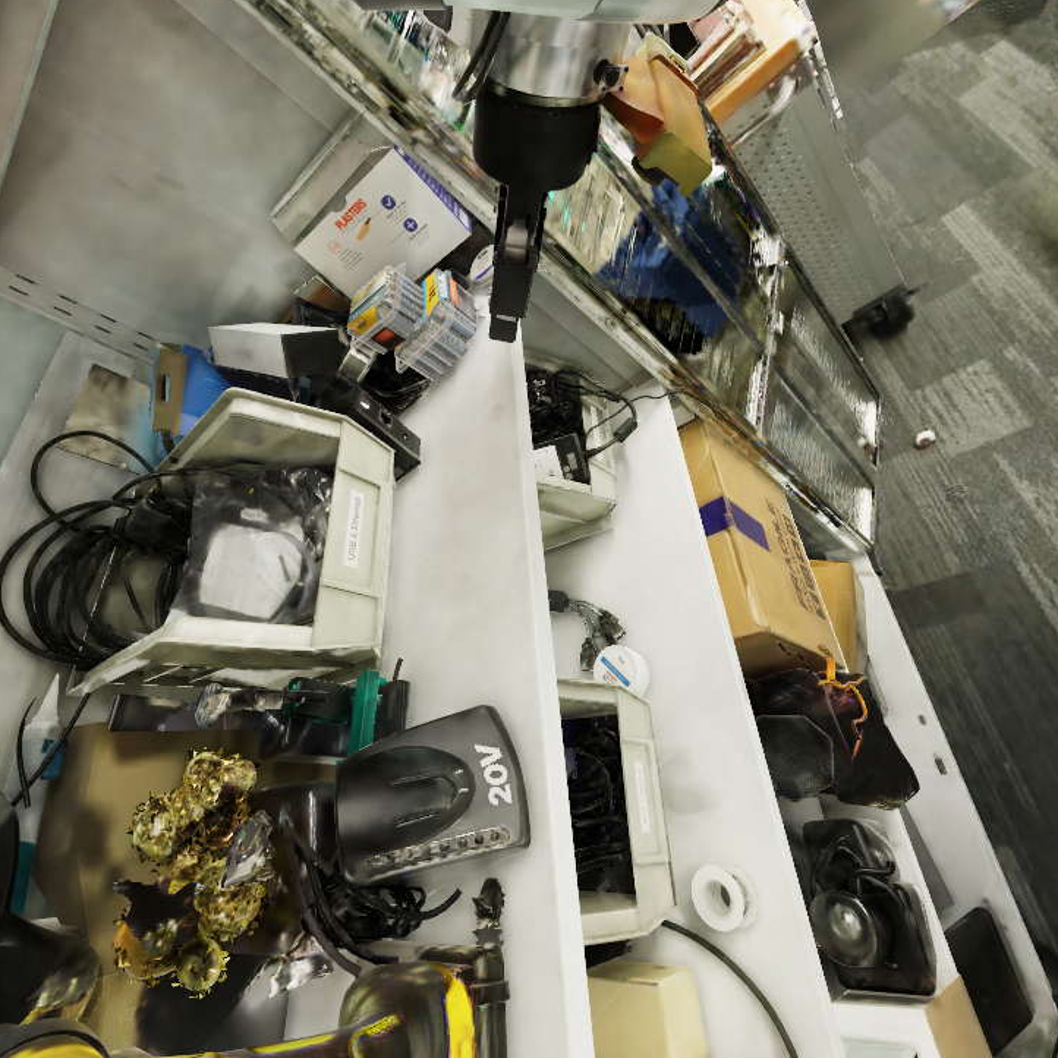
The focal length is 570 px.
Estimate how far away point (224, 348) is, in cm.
62.1
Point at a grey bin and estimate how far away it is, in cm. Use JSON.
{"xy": [642, 778], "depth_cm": 56.0}
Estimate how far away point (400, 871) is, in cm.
31.7
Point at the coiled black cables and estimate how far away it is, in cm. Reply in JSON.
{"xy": [167, 520], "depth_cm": 56.6}
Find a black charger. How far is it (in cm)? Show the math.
Position in the image: (391, 800)
Endpoints: (337, 849), (522, 775)
Span in the image = sqrt((522 - 337)^2 + (849 - 775)^2) = 199 px
Actual span ≈ 11.3 cm
Depth = focal length * actual span / span in the image = 570 * 11.3 / 199 = 32.4 cm
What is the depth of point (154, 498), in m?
0.566
